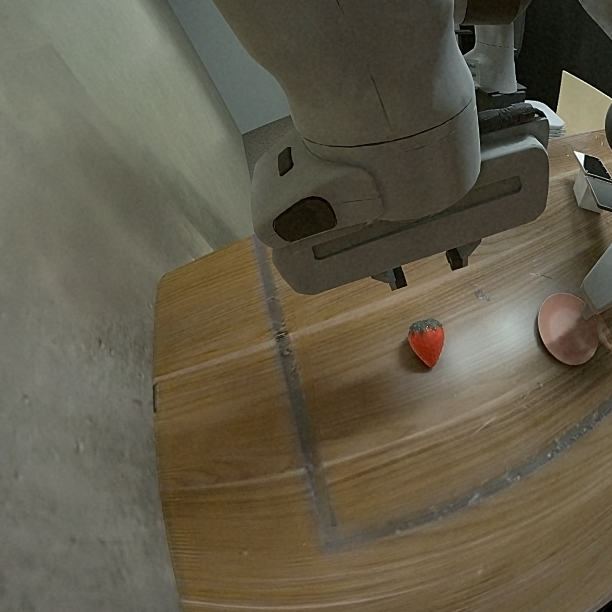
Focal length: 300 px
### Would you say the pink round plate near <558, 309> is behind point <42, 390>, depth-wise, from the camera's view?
yes

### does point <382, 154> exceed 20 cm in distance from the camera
no

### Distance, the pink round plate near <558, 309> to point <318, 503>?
38.0 cm

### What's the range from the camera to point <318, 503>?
28.7 cm

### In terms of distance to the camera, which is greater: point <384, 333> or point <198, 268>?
point <198, 268>

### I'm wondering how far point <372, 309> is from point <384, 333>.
3.8 cm

